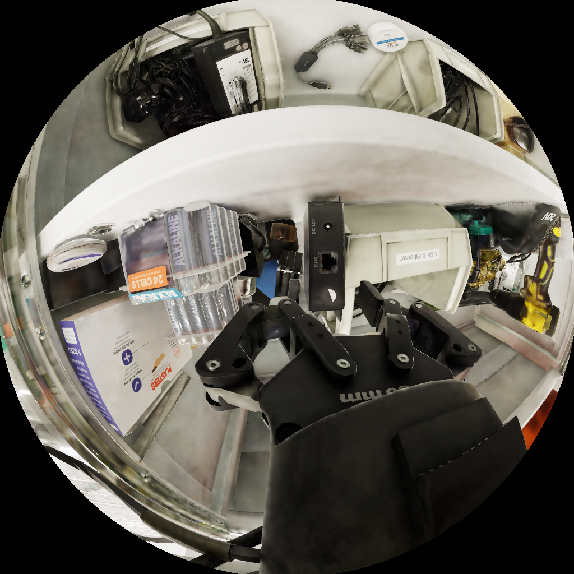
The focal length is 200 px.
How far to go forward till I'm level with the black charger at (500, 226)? 45 mm
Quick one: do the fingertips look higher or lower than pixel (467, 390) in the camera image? Higher
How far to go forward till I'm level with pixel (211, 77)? 58 mm
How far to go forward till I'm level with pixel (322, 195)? 19 mm
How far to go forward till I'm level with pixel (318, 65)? 219 mm
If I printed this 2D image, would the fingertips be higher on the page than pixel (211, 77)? No
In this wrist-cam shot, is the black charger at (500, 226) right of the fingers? Yes
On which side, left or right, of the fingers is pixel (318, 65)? Right
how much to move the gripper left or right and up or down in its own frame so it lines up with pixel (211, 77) 121 mm left; 234 mm up
